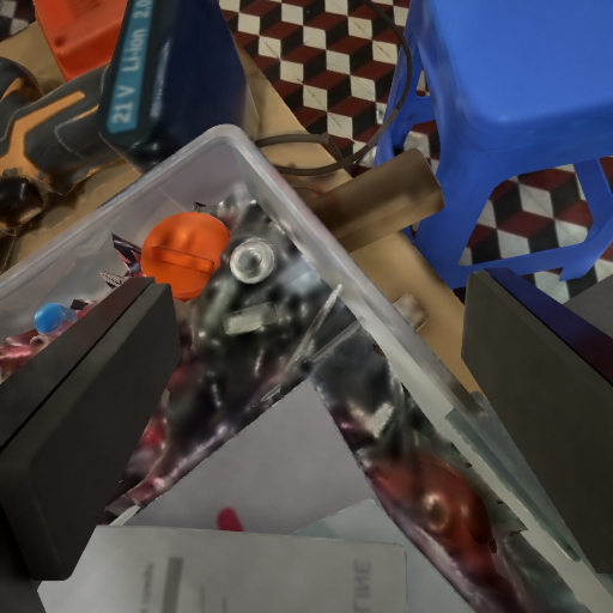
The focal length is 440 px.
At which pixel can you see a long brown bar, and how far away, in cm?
[346,208], 18.8 cm

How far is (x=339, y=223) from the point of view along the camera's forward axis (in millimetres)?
187

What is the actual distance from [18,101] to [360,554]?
30.2 centimetres

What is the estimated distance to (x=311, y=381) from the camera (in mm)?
113

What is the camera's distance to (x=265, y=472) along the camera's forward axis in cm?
10.6

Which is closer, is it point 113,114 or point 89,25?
point 113,114

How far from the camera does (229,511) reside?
10.5cm

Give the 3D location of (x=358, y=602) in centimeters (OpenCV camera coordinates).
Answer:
(1.1, 6.2, 9.3)

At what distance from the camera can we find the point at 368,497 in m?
0.102

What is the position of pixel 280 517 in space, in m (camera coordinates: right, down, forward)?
(-0.006, 0.049, 0.103)

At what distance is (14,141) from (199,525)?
0.794ft

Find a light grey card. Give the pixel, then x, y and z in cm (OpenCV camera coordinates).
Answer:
(289, 478), at (-0.4, 4.1, 10.5)

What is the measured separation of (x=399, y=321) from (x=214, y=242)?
61 mm

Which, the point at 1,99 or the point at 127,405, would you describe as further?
the point at 1,99

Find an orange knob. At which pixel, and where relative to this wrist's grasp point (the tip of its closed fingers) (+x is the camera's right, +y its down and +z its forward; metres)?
(175, 260), offset (-0.041, -0.015, 0.054)

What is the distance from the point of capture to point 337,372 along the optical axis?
11.6 centimetres

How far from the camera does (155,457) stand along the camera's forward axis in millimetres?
124

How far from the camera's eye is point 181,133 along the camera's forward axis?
183mm

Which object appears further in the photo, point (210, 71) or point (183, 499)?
point (210, 71)

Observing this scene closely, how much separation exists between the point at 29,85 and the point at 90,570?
0.948 feet
